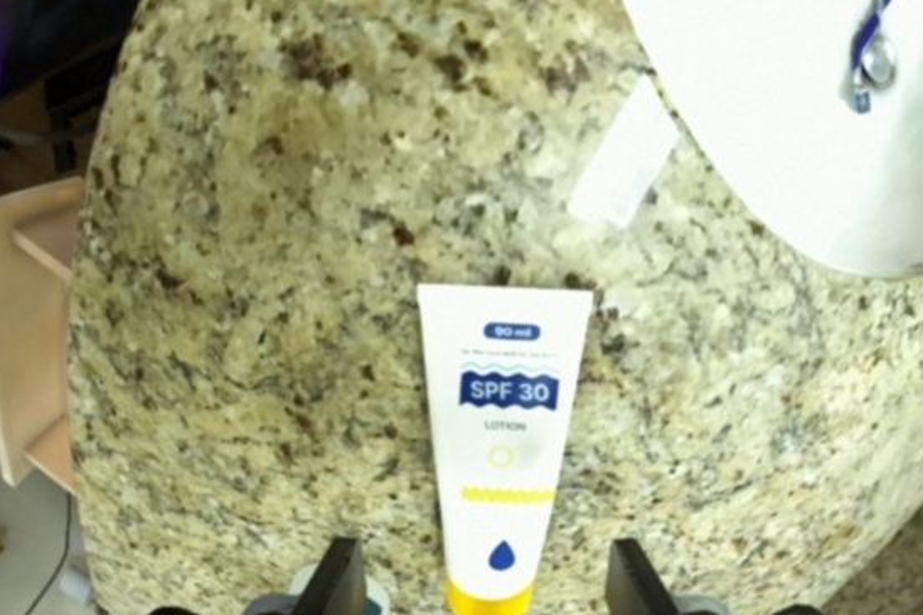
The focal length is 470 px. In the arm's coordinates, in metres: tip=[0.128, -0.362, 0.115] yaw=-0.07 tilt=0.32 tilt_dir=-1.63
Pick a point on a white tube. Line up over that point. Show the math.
White tube: at (480, 450)
Going straight down, the gripper lands at: (484, 446)
Offset right in the image ≈ -0.002 m
Offset up in the image ≈ -0.002 m
Image right, in the arm's axes = (cos(yaw), sin(yaw)) = (cos(-0.07), sin(-0.07)) = (0.998, -0.070)
Image up, in the arm's axes = (-sin(yaw), cos(yaw)) = (0.070, 0.998)
Move = offset right × image right + offset up × image up = -0.002 × (0.998, -0.070) + (-0.002) × (0.070, 0.998) = (-0.002, -0.002) m
Target = tip + move = (0.128, -0.362) + (-0.002, -0.002) = (0.126, -0.364) m
Length of the move = √((-0.002)² + (-0.002)²) = 0.003 m
Lined up before moving (within 0.02 m)? 0.003 < 0.02, so yes
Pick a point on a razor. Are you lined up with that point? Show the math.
Razor: at (871, 27)
Going straight down, the gripper lands at: (484, 446)
Offset right in the image ≈ 0.305 m
Offset up in the image ≈ 0.229 m
Image right, in the arm's axes = (cos(yaw), sin(yaw)) = (cos(-0.07), sin(-0.07)) = (0.998, -0.070)
Image up, in the arm's axes = (-sin(yaw), cos(yaw)) = (0.070, 0.998)
Move = offset right × image right + offset up × image up = 0.305 × (0.998, -0.070) + 0.229 × (0.070, 0.998) = (0.320, 0.207) m
Target = tip + move = (0.128, -0.362) + (0.320, 0.207) = (0.448, -0.155) m
Length of the move = √(0.320² + 0.207²) = 0.381 m
Lined up (within 0.02 m)? 0.381 ≥ 0.02, so no
